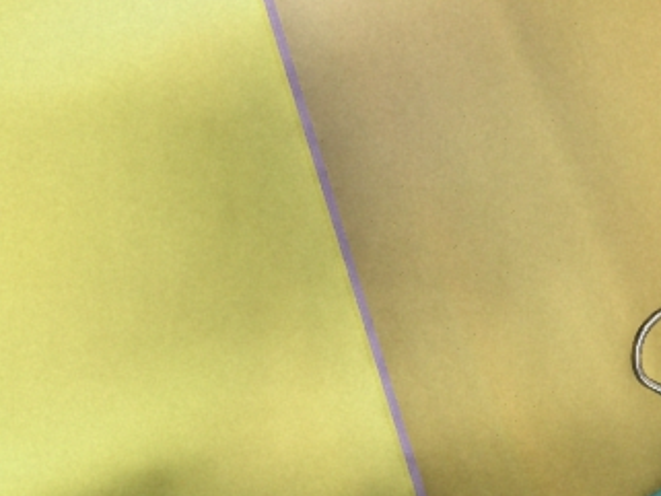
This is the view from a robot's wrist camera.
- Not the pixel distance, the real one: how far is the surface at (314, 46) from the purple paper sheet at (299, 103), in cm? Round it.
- 1 centimetre
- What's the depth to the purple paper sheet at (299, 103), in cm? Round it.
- 18 centimetres
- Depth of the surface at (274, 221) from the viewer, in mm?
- 181 millimetres
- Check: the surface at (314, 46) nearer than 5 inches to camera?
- nope
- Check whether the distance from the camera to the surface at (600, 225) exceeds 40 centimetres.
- nope
